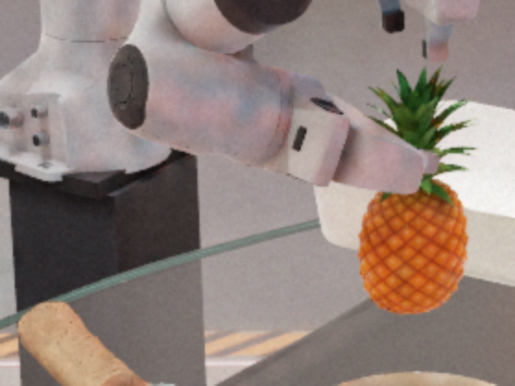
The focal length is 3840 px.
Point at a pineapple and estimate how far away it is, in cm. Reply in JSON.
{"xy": [423, 266], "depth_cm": 334.9}
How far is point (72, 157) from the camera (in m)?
3.920
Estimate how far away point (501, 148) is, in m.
3.855
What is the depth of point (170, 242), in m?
3.992
